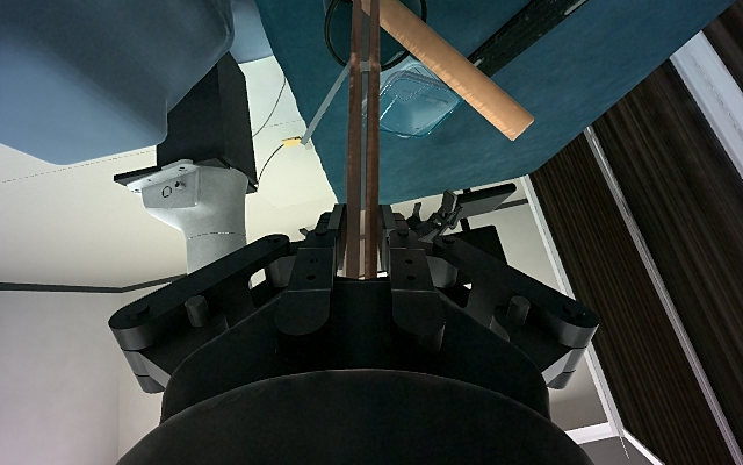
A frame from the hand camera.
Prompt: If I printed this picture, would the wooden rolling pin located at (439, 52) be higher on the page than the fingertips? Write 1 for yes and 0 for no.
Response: 1

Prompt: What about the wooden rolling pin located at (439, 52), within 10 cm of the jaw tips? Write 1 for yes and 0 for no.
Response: 0

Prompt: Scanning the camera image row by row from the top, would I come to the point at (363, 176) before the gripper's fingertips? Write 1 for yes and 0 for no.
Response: 1

